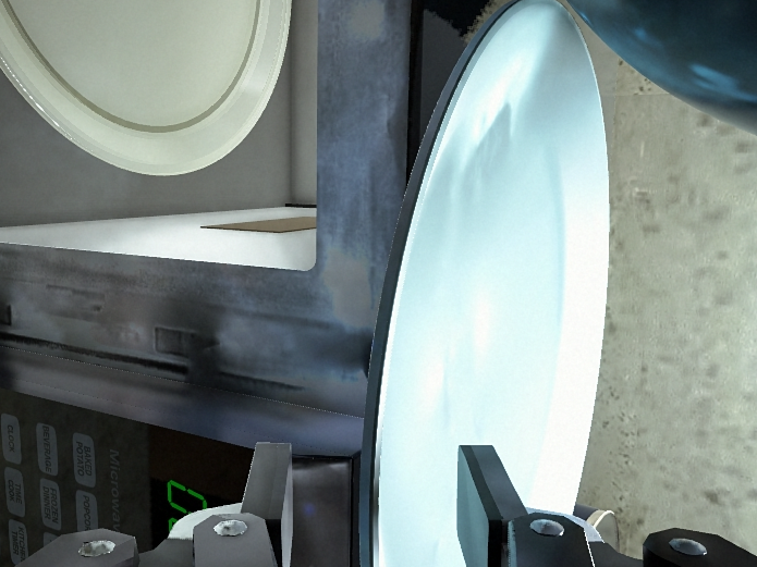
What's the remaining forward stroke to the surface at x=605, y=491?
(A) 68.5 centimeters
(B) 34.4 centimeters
(B)
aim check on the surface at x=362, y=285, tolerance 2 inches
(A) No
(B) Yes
(B)
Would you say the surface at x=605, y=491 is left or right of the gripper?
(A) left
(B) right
(B)
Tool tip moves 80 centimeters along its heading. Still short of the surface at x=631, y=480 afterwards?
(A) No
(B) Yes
(A)
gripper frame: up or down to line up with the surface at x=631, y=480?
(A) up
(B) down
(B)
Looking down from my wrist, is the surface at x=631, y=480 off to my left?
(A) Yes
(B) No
(B)
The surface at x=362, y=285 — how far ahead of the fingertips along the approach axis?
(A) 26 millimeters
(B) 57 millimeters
(B)
